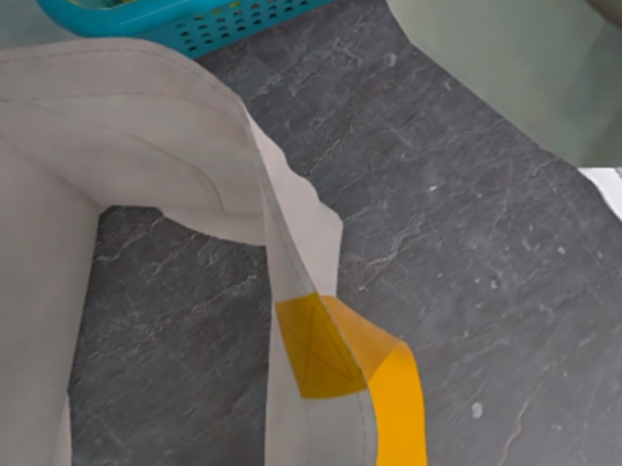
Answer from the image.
point [614, 242] observed depth (inches) = 13.7
point [473, 355] to point [614, 242] straight line (inches) = 4.4
point [548, 161] depth (inches) = 14.3
